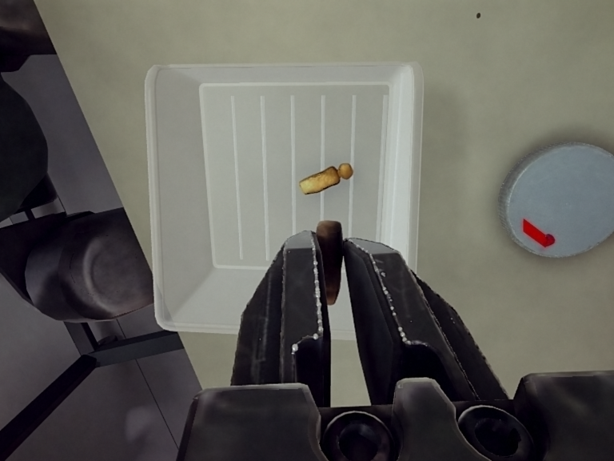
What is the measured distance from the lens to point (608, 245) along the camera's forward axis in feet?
0.58

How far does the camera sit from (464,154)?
0.17 metres

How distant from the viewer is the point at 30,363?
4.009 ft

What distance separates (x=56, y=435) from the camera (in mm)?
1302

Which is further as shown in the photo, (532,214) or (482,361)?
(532,214)

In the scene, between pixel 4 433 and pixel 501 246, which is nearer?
pixel 501 246

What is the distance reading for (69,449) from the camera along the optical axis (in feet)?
4.31

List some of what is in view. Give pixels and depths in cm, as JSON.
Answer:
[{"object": "grey jar lid", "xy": [545, 202], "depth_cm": 16.5}]

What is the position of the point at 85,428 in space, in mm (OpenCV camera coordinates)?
(-739, 659, 1280)

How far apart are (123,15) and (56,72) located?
0.99 m

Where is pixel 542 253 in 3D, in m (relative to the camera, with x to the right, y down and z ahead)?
(0.105, 0.010, 0.172)

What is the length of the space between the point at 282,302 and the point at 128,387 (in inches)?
53.78

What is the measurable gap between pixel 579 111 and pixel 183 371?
1.22m

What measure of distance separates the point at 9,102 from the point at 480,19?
0.33 metres

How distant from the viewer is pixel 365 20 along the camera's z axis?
0.523 feet

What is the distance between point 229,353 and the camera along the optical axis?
0.21 meters

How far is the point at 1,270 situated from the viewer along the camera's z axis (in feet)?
1.00

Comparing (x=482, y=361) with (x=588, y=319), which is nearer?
(x=482, y=361)
